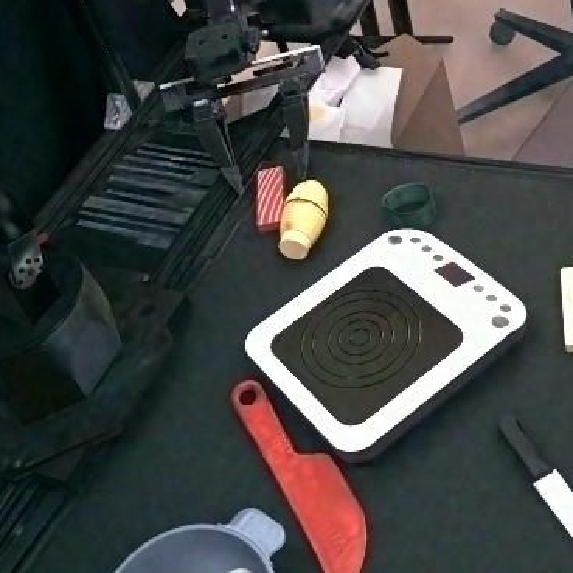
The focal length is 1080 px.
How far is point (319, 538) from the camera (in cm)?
73.1
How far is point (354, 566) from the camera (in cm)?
71.0
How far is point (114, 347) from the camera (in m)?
0.865
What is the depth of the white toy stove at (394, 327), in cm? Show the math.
Actual size: about 18.1 cm
Endpoints: (295, 408), (473, 265)
Size in pixels = sqrt((473 - 295)^2 + (408 - 265)^2) = 228 px
Distance = focal length * actual size / size in pixels = 1080 * 18.1 / 228 = 85.7 cm
